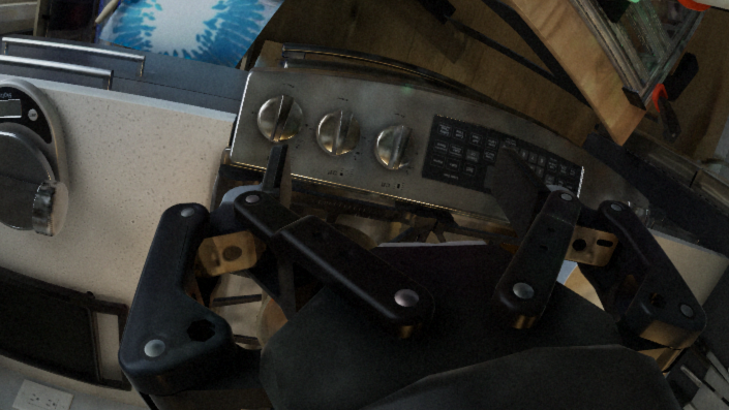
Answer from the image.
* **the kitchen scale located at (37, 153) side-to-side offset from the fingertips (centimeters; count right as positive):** -38.0
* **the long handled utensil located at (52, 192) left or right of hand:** left
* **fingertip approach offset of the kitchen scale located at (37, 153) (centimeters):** 21.3
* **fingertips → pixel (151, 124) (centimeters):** 37.0
